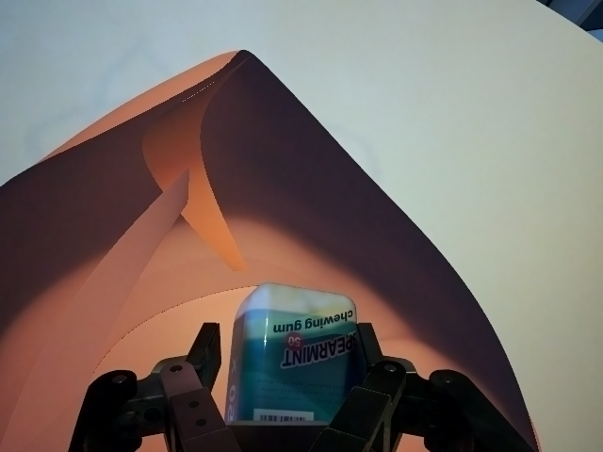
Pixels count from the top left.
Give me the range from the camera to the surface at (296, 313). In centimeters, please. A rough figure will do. Looks like 19 cm.
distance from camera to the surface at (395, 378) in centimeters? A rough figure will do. It's 15 cm away.
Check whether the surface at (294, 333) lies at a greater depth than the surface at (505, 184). no
